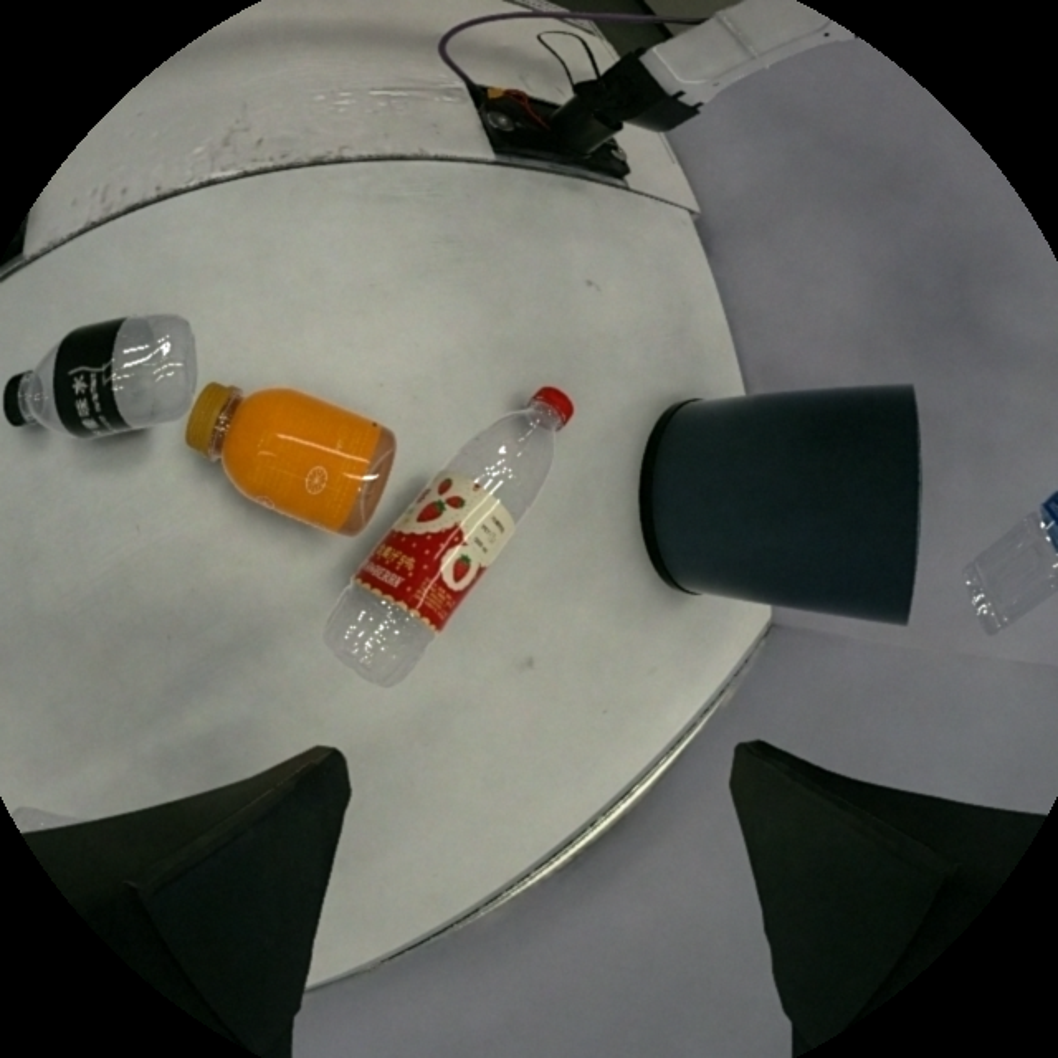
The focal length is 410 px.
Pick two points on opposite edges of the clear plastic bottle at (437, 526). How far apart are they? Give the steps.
Actual size: about 6.0 cm
Edges: (409, 505), (490, 565)
Size in pixels = sqrt((490 - 409)^2 + (565 - 505)^2) = 101 px
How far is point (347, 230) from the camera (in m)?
0.217
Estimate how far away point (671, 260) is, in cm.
42.3
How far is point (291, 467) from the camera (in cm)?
16.8
